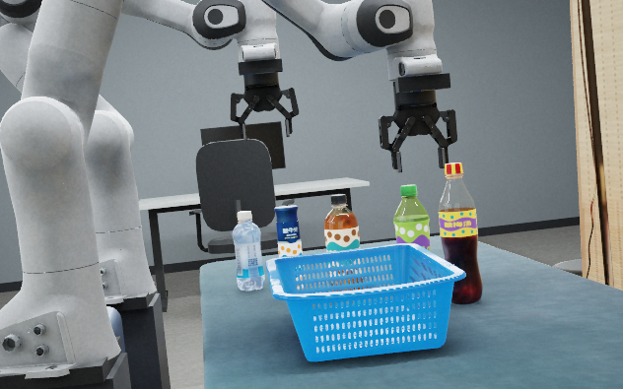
### Find the real distance, not the image one, between the clear water bottle @ (246, 253) and point (460, 346). In metres, please. Number only.
0.65

### Estimate the true distance between the blue basket @ (420, 270) and the brown tea bottle @ (345, 225). In metres, please. Number only.
0.23

### Camera-to-brown tea bottle @ (345, 225) range, in metres? Number only.
1.51

